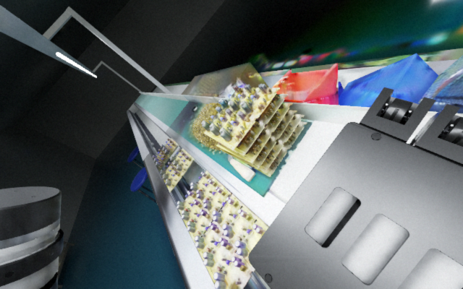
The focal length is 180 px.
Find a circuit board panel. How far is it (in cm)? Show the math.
Position in the image: (209, 201)
Opposite edges: (185, 224), (217, 180)
Span in pixels = √((217 − 185)² + (224 − 180)²) = 54 px
Actual span ≈ 14.4 cm
Depth = focal length × actual span ÷ span in pixels = 180 × 14.4 ÷ 54 = 48.0 cm
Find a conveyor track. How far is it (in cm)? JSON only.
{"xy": [189, 275], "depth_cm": 39.0}
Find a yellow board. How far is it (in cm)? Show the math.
Position in the image: (181, 158)
Opposite edges: (165, 182), (187, 152)
Span in pixels = √((187 − 165)² + (182 − 152)²) = 37 px
Actual span ≈ 14.1 cm
Depth = focal length × actual span ÷ span in pixels = 180 × 14.1 ÷ 37 = 68.6 cm
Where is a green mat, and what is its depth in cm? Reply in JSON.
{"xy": [174, 116], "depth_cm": 114.1}
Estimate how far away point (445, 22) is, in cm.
121.3
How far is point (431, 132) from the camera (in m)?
0.110
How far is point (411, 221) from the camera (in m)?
0.104
